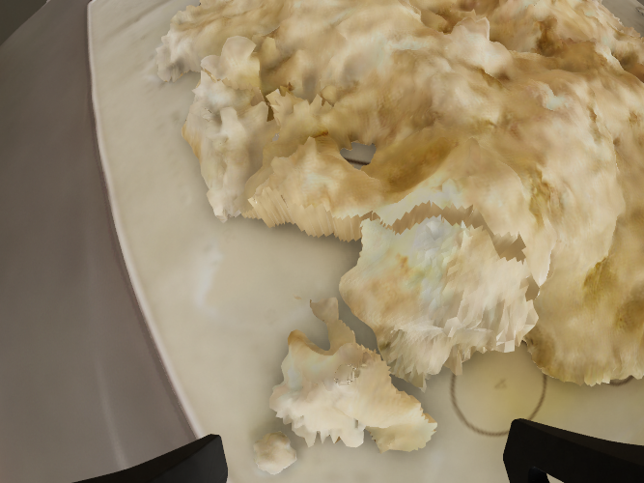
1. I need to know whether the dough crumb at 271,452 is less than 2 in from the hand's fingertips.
nope
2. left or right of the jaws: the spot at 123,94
left
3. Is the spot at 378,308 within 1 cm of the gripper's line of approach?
nope
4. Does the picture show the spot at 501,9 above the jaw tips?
yep
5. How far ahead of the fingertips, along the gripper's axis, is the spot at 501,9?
11 cm
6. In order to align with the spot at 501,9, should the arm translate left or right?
right
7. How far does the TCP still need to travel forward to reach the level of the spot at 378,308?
5 cm
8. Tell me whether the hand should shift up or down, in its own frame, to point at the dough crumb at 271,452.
down
